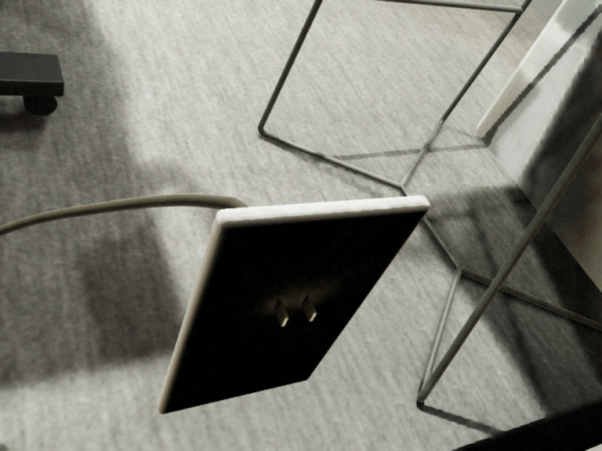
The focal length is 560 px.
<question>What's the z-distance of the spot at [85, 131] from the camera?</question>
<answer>Approximately 887 millimetres</answer>
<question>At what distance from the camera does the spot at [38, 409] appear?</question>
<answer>Approximately 596 millimetres</answer>
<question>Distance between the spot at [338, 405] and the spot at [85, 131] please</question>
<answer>Approximately 573 millimetres</answer>
